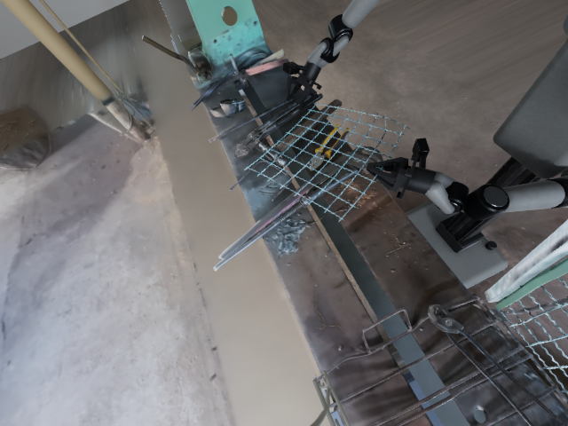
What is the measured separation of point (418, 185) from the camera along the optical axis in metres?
0.552

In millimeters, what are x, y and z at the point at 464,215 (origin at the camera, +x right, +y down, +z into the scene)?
(796, 10, 1093)

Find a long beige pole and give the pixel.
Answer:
(69,59)

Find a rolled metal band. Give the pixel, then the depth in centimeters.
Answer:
(232, 106), 95.2 centimeters

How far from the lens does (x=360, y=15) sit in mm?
701

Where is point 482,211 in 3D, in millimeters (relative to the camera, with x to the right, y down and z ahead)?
(413, -3, 517)

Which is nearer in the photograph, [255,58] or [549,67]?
[549,67]

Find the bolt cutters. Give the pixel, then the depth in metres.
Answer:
(240, 153), 0.870 metres

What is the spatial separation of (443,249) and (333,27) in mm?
1136

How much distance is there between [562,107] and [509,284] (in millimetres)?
386

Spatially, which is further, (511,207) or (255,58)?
(255,58)

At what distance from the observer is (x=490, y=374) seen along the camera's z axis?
1.553 feet

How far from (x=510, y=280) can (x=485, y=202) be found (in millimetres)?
160

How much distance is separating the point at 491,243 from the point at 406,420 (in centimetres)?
111.8

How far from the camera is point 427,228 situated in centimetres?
134.3

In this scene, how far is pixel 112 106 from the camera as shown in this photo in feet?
6.808

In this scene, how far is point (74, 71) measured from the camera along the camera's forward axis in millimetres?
1803

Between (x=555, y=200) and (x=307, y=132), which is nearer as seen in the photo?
(x=555, y=200)

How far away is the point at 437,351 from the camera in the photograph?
0.512 meters

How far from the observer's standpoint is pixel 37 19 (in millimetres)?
1545
